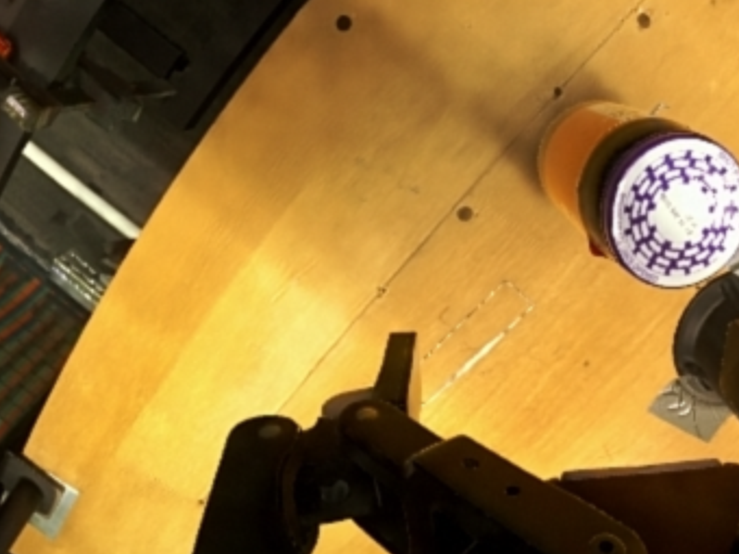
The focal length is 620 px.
Input: Between pixel column 687, row 363 and pixel column 631, row 307, how far is it? Answer in millimeters. Return JSON.
Output: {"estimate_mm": 62}
Input: Please report the distance between the lens and pixel column 238, row 309. Answer in millimeters. Return JSON.
Output: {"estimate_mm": 391}
Input: Next: pixel column 5, row 261 or pixel column 518, row 114, which is closer to the camera? Return JSON.
Output: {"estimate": "pixel column 518, row 114"}
Input: What's the depth of pixel column 66, row 416 in this frame? Answer in millimeters. Return JSON.
Output: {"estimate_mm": 430}
Input: Compute the depth of pixel column 631, row 307 in camera coordinates. Answer in millimeters. Return JSON.
Output: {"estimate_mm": 376}
Input: Depth reading at pixel column 627, row 240? Answer in millimeters. Return JSON.
Output: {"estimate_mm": 227}
Input: How far are pixel column 5, row 261 and pixel column 238, row 309 from each other? Answer in millimeters. Return JSON.
Output: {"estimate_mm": 989}
Input: Does pixel column 687, row 363 fall at a range of less than 700 millimetres from the camera? Return JSON.
Output: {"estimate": true}
